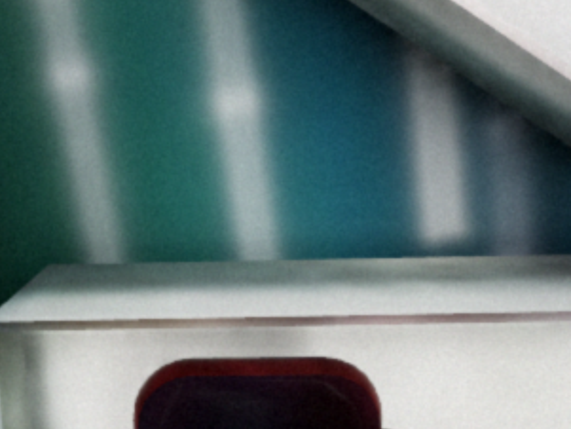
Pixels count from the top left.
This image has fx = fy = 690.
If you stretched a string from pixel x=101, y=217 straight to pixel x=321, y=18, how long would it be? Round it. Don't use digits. Three inches.
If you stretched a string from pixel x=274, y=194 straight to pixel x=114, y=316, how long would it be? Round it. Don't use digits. Two inches.
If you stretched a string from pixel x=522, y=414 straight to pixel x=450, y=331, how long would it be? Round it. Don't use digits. One inch.
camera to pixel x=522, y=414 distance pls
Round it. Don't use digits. Six inches.
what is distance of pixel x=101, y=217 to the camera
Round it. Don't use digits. Seven inches.
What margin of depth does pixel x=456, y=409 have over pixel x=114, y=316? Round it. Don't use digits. One inch.
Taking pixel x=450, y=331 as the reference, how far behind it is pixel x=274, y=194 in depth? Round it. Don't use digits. One inch.
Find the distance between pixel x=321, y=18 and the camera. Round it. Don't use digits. Seven inches.
